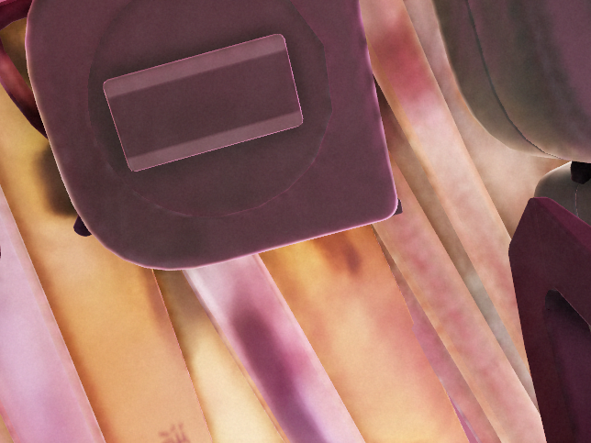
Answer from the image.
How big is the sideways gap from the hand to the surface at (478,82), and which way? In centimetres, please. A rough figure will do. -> 5 to the right
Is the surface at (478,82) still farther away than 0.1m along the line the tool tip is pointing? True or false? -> False.
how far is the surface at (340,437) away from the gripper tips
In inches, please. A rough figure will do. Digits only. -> 4
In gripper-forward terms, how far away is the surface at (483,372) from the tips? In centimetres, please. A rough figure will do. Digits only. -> 2
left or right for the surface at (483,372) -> right
